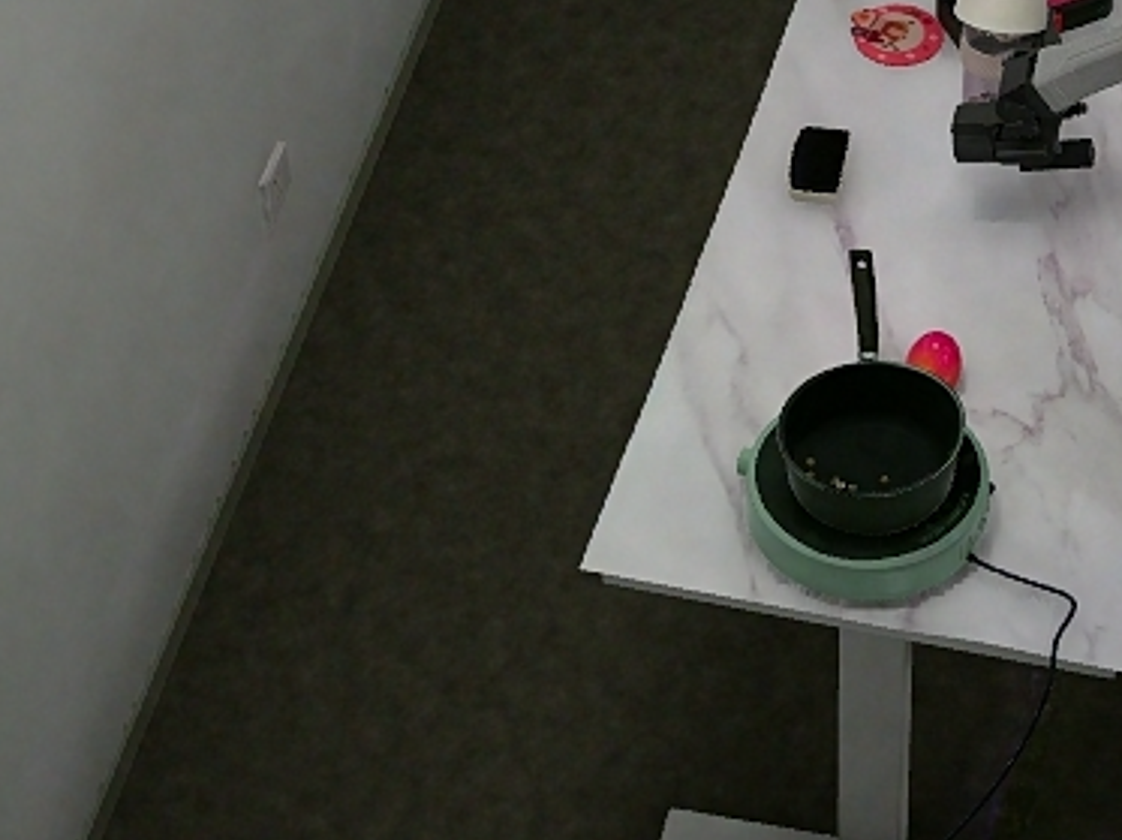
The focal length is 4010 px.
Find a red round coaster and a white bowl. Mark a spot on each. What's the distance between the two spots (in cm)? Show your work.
Red round coaster: at (912, 28), depth ~ 509.4 cm
White bowl: at (994, 10), depth ~ 477.5 cm
Difference across the image ~ 8.1 cm
Depth difference = 509.4 - 477.5 = 31.9 cm
Straight-line distance = sqrt(difference across the image**2 + depth difference**2) = sqrt(8.1**2 + 31.9**2) = 32.9 cm
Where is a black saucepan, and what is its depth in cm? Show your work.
Location: (873, 438)
Edge pixels: (815, 373), (963, 436)
Apparent size = sqrt((963 - 815)**2 + (436 - 373)**2) = 161 px
Real size ~ 18.1 cm
Distance from the camera = focal length * real size / apparent size = 4010 * 18.1 / 161 = 450.8 cm
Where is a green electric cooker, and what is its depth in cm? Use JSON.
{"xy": [843, 567], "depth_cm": 442.7}
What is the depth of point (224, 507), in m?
5.47
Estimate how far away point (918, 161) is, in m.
4.94
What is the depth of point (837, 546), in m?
4.44
